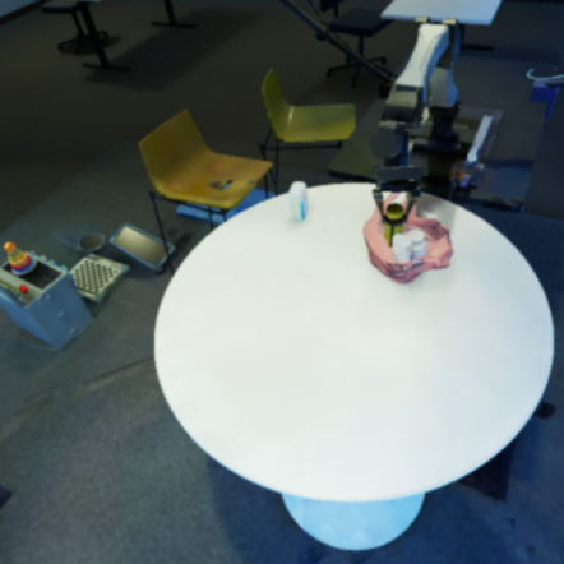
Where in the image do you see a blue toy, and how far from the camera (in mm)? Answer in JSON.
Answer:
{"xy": [55, 323], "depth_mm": 2370}

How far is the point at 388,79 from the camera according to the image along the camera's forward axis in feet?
5.52

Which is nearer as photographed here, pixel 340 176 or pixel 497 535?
pixel 340 176

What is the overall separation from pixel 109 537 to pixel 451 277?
5.331 ft

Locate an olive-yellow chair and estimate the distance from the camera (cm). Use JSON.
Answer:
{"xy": [342, 119], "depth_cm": 235.5}

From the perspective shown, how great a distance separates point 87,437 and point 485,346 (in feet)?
5.97

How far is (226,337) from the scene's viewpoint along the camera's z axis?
3.466ft

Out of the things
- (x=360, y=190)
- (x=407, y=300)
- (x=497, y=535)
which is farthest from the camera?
(x=497, y=535)

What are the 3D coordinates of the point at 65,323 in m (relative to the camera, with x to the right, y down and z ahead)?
(-1.127, 0.217, 2.425)

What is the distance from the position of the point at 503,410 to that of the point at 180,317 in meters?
0.73

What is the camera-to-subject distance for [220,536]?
1.74 m

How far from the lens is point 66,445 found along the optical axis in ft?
6.79

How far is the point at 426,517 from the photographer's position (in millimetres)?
1698

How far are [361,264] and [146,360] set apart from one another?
1.55 meters

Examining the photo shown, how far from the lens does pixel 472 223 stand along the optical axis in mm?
1193

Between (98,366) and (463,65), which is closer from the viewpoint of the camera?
(463,65)

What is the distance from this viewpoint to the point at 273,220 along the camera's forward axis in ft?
4.31

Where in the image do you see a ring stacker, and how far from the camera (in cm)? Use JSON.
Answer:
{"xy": [21, 260], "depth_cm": 228.3}

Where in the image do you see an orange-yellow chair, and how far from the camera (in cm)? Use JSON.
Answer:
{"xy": [170, 162], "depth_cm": 208.1}

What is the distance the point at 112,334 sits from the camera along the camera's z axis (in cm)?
247.9

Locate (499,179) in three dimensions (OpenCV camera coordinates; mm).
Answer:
(641, -302, 1328)

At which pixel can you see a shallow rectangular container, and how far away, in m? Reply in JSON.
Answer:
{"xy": [160, 258], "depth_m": 2.812}
